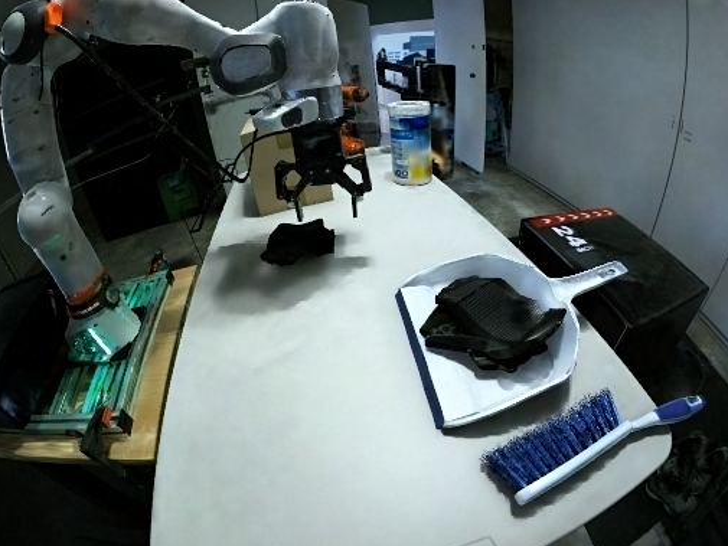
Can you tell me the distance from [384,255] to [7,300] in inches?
42.09

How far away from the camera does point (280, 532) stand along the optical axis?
23.2cm

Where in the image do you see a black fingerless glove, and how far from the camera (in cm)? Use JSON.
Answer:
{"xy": [512, 333], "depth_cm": 36.6}

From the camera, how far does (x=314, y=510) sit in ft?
0.822

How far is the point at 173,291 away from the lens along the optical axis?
0.795 metres

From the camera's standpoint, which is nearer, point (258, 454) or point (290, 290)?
point (258, 454)

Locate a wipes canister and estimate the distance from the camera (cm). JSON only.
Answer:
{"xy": [410, 157], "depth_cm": 77.5}

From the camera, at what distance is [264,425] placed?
0.331 m

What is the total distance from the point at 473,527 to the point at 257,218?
2.458 feet

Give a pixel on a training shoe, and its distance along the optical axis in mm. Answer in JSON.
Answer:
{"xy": [665, 486], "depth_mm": 667}

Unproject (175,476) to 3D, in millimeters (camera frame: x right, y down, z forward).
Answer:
(-212, 228, 274)

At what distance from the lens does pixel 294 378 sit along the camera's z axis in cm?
38.4

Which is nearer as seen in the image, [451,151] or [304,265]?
[304,265]

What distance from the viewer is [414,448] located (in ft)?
0.974

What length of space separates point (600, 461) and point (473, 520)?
15.2cm

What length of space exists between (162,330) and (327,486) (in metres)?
0.605

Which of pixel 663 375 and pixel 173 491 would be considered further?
pixel 663 375

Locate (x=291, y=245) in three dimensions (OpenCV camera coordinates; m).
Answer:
(-0.135, -0.051, 0.601)

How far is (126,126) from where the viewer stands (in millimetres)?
923

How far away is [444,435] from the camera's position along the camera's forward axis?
0.304m
